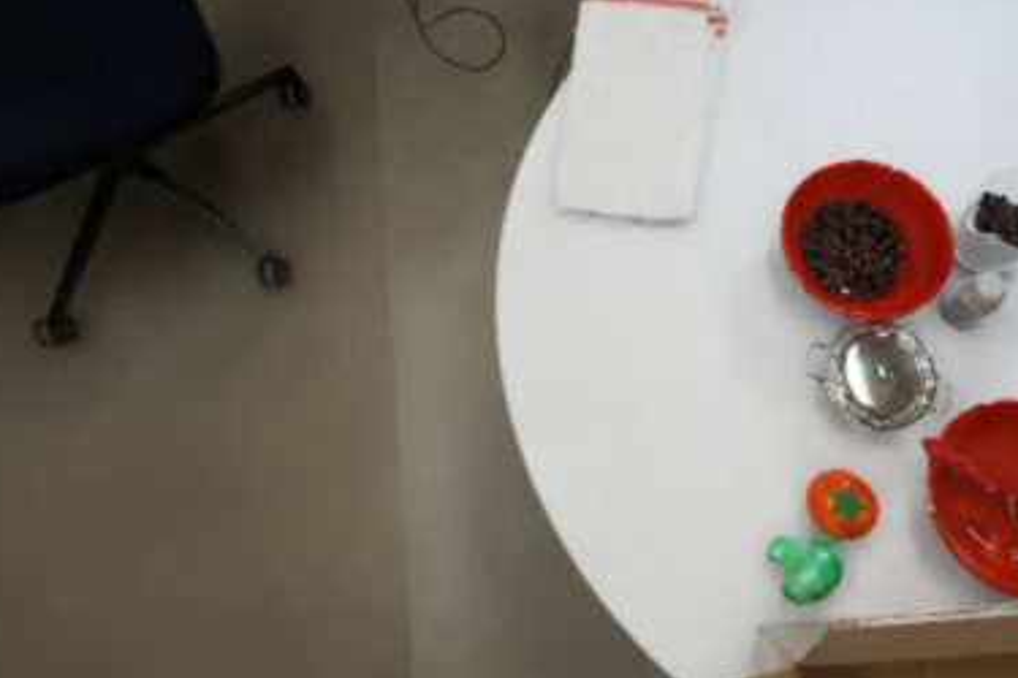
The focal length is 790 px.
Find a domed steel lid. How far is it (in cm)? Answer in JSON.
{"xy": [875, 367], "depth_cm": 70.6}
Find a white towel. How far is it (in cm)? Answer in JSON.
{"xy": [609, 126], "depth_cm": 83.6}
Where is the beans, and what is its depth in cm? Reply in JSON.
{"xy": [875, 277], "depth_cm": 77.8}
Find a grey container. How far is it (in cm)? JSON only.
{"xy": [970, 313], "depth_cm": 72.7}
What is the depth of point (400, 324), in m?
1.538
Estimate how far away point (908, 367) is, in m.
0.706
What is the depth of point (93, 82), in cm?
119.1
